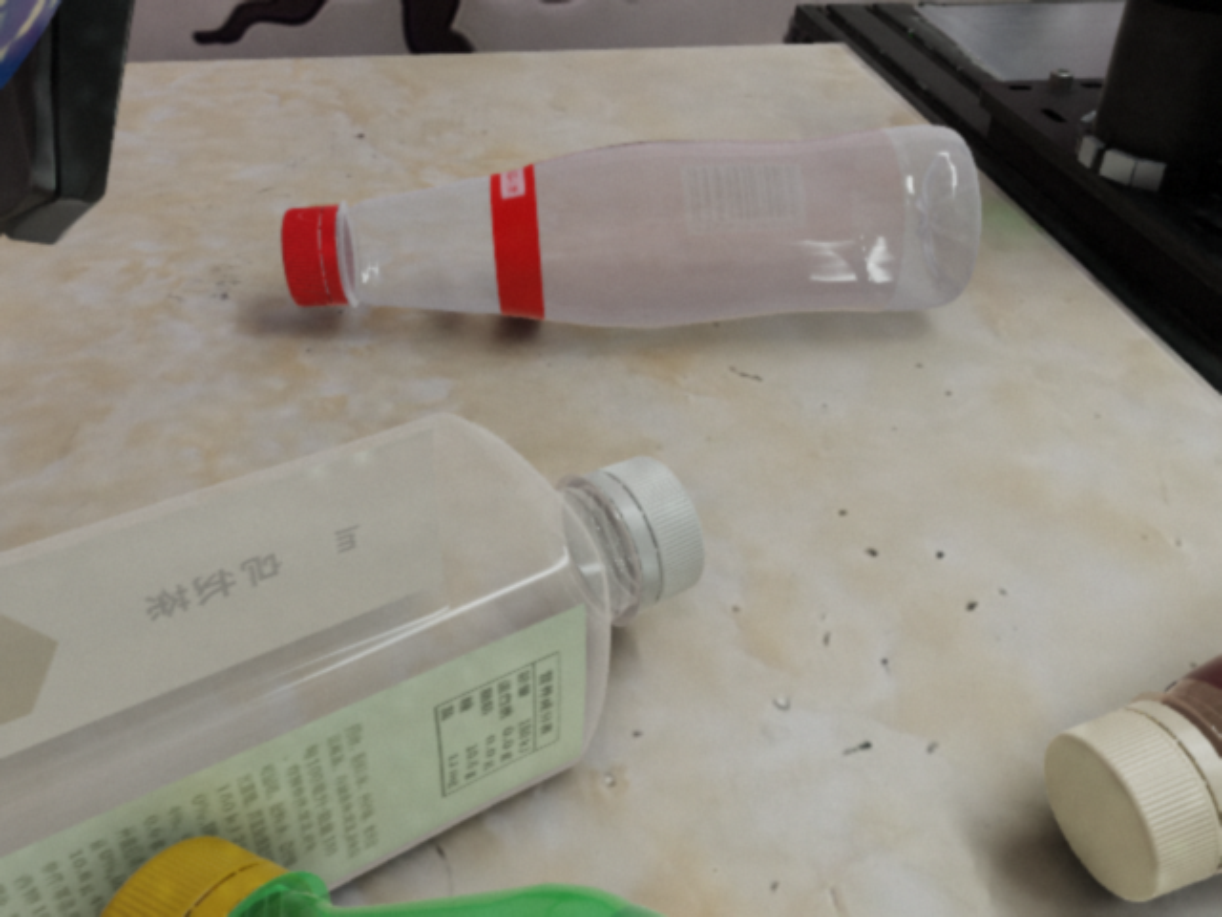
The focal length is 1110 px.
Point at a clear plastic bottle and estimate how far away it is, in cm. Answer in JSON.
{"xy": [919, 191], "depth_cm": 31.5}
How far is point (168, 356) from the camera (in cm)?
33.0
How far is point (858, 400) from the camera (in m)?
0.32
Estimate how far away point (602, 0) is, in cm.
66.1
